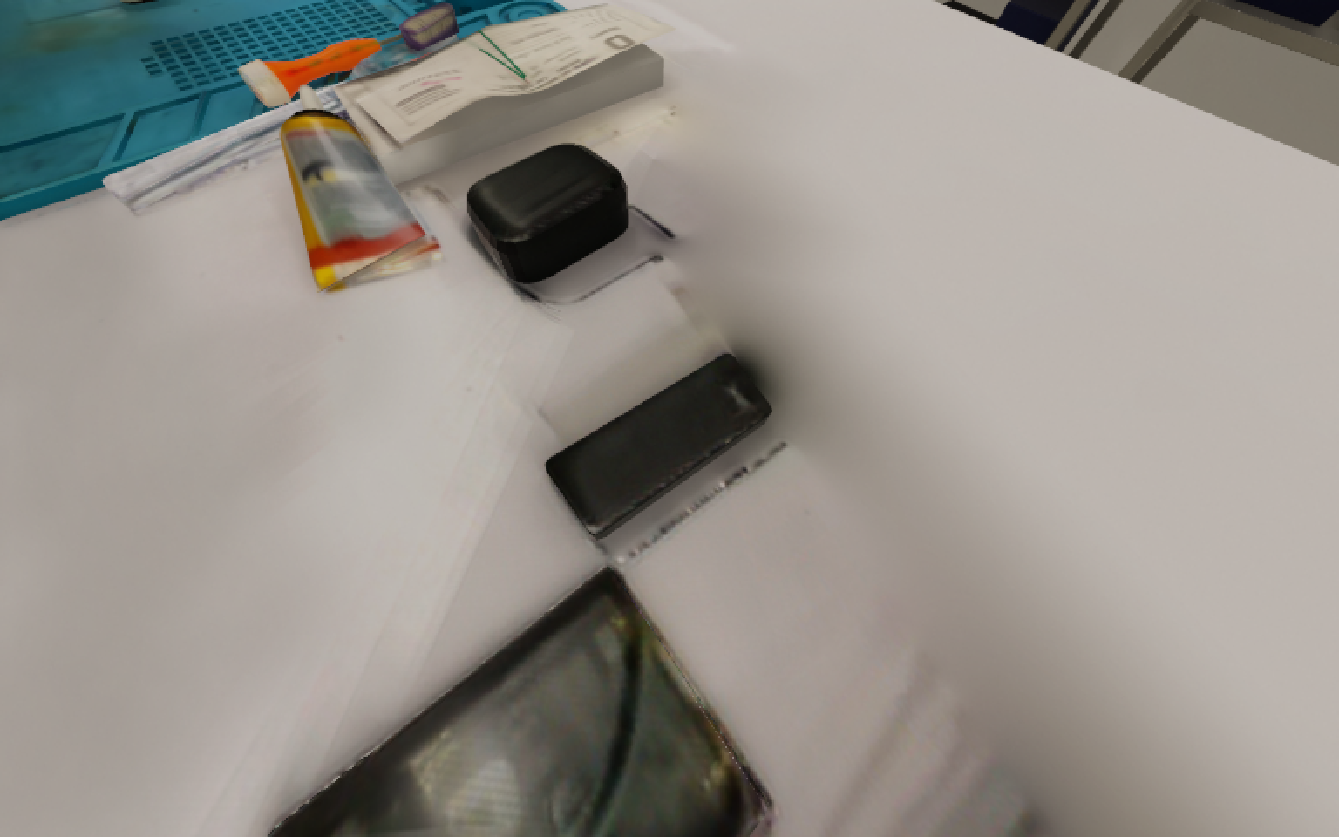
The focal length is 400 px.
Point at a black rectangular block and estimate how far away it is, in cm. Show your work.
Location: (679, 422)
Edge pixels: (568, 503), (749, 377)
Span in the image = sqrt((749 - 568)**2 + (503 - 377)**2) = 221 px
Real span ~ 7.0 cm
Depth = focal length * real span / span in the image = 400 * 7.0 / 221 = 12.7 cm
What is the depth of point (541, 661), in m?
0.10
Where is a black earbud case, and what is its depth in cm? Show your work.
Location: (548, 206)
Edge pixels: (483, 243), (622, 174)
Span in the image = sqrt((622 - 483)**2 + (243 - 174)**2) = 155 px
Real span ~ 6.1 cm
Depth = focal length * real span / span in the image = 400 * 6.1 / 155 = 15.7 cm
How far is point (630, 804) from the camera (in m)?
0.09
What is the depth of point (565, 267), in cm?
16.4
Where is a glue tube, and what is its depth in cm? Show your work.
Location: (340, 208)
Edge pixels: (292, 115), (372, 265)
Span in the image = sqrt((372 - 292)**2 + (265 - 115)**2) = 170 px
Real span ~ 7.4 cm
Depth = focal length * real span / span in the image = 400 * 7.4 / 170 = 17.4 cm
